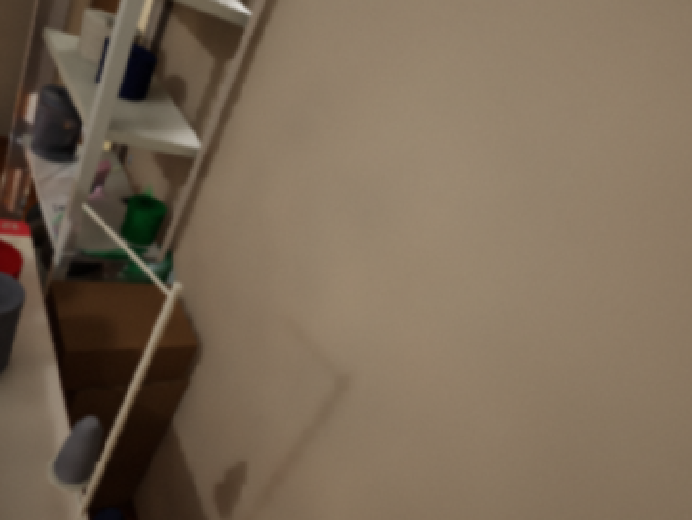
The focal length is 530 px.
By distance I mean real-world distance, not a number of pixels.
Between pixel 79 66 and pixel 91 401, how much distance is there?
3.245 feet

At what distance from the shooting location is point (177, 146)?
4.635ft

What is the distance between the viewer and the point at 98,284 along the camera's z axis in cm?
143.0

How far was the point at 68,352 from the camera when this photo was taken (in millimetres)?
1203

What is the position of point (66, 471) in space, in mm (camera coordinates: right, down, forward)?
(-468, 347, 820)

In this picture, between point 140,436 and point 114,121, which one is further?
point 140,436

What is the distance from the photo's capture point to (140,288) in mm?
1507

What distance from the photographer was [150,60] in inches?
57.86

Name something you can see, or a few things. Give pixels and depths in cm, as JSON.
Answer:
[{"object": "grey thread cone", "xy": [81, 455], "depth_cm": 81.0}]

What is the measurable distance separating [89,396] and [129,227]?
0.54 m

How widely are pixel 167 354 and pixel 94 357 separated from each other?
196 millimetres

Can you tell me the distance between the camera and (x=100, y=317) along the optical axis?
4.391ft

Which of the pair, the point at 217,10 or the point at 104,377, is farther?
the point at 104,377

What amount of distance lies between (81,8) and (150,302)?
207.3 cm

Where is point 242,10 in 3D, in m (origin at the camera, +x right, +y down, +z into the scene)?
(-0.270, -0.618, 1.289)

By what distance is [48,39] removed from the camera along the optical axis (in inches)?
62.52

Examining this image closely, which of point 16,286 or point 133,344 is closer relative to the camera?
point 16,286

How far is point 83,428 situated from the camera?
800 millimetres
